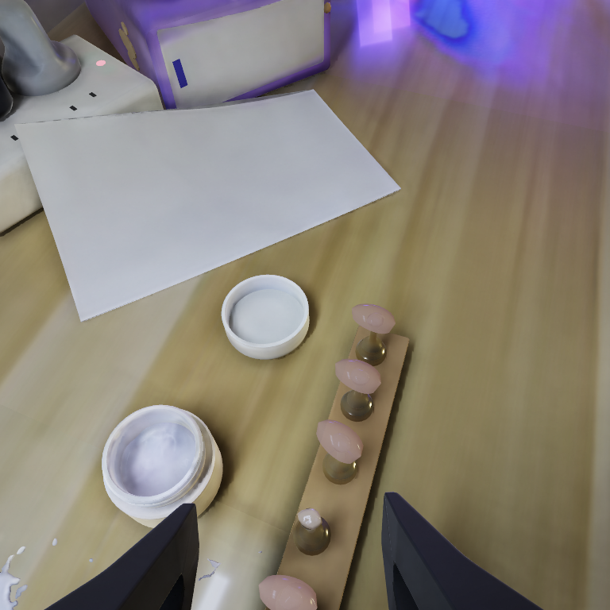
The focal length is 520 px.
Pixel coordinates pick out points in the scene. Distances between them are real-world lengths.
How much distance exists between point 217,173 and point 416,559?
0.678 ft

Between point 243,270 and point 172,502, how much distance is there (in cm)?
10.2

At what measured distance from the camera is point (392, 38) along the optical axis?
320mm

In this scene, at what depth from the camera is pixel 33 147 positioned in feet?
0.738

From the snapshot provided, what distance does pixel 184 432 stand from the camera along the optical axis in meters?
0.168

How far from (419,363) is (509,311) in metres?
0.044

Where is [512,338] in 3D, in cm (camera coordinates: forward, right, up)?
(19.9, 8.0, -1.3)

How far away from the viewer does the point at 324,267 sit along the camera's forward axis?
0.222m

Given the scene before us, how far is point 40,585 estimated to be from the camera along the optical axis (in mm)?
157

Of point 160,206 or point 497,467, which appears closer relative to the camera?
point 497,467

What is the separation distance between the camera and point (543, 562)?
0.512ft

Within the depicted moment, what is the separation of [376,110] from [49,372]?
0.206 meters

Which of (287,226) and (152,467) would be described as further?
(287,226)

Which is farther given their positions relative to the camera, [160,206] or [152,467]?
[160,206]

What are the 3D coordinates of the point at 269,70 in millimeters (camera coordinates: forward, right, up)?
(281, -19, 127)

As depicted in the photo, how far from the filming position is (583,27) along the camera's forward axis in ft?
1.048

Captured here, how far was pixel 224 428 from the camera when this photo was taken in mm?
183
